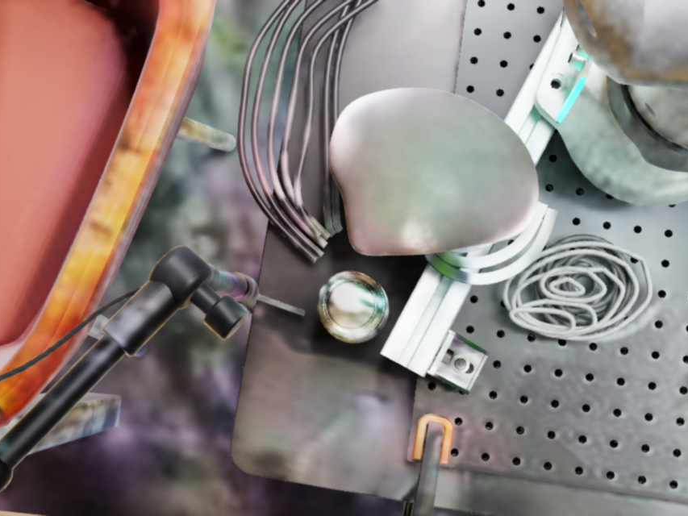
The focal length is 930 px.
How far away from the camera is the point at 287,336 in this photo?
792mm

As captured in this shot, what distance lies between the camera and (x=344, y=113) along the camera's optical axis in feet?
2.35

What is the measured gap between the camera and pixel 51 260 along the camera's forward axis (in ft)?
3.85

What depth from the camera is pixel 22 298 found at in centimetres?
114.0

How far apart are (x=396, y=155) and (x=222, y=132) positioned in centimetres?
88.3

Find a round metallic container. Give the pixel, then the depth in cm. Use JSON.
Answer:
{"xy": [354, 300], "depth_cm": 73.2}

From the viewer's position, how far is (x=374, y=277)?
794 millimetres

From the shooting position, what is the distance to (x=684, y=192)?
709 mm

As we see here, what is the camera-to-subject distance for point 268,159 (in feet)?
2.59

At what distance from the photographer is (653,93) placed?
1.825 ft

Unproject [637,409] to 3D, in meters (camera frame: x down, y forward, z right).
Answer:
(0.124, 0.759, 0.240)

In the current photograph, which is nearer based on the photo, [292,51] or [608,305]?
[608,305]

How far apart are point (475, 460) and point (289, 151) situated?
0.31m

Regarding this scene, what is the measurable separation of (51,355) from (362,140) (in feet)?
1.06

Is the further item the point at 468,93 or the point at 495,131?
the point at 468,93

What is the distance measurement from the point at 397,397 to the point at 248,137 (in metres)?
0.89

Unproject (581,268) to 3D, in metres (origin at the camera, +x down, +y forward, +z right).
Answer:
(0.008, 0.749, 0.191)

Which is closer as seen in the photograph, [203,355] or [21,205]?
[21,205]
